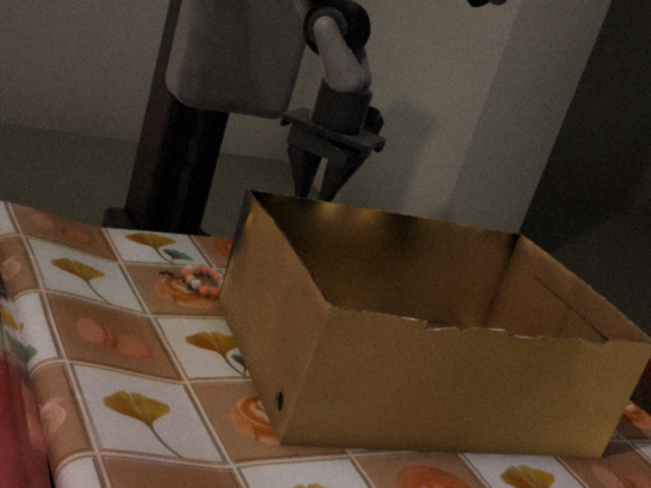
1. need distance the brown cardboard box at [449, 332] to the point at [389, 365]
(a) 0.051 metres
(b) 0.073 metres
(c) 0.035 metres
a
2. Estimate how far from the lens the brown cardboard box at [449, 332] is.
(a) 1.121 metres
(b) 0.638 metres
b
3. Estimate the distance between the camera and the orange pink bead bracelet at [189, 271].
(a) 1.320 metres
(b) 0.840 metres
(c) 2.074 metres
b
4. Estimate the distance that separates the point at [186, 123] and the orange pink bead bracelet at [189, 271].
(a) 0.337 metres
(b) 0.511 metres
b
